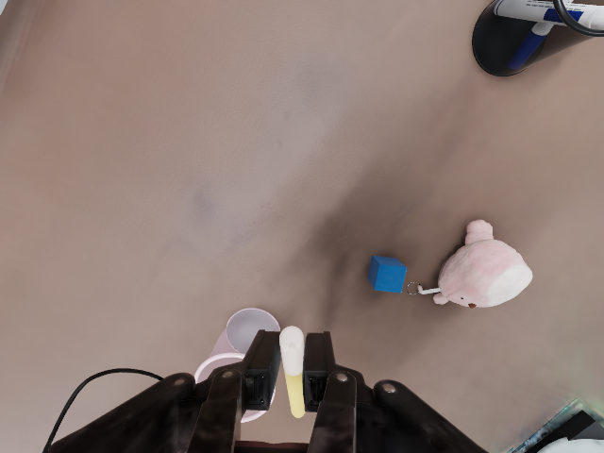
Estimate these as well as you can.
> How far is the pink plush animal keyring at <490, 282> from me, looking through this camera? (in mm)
The pink plush animal keyring at <490, 282> sits about 264 mm away.
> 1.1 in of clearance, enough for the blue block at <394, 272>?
no
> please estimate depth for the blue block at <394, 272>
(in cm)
29.5 cm, roughly.
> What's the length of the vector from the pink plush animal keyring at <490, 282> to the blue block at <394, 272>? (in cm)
The distance is about 9.9 cm.
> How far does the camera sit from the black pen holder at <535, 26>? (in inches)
It's roughly 8.2 in from the lens.
